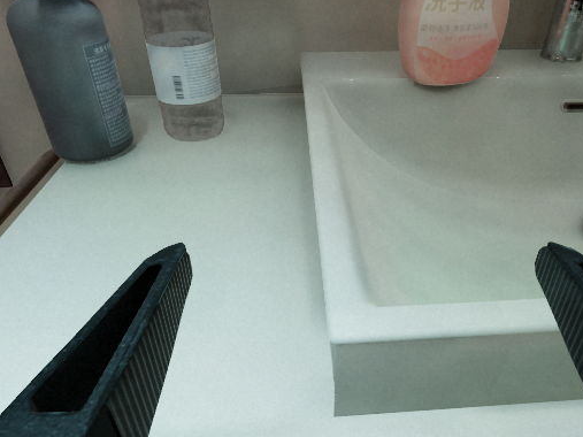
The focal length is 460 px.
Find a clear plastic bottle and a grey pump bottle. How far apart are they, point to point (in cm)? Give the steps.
Clear plastic bottle: pixel (173, 38), depth: about 40.5 cm
Grey pump bottle: pixel (55, 22), depth: about 36.0 cm
Difference in the image plane: about 7.7 cm
Depth difference = 40.5 - 36.0 = 4.5 cm
Total distance = sqrt(difference in the image plane^2 + depth difference^2) = sqrt(7.7^2 + 4.5^2) = 8.9 cm
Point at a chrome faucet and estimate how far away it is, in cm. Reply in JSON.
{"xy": [569, 37], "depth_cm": 49.1}
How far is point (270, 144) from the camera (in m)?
0.468
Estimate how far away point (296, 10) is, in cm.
52.3
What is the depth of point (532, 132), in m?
0.473
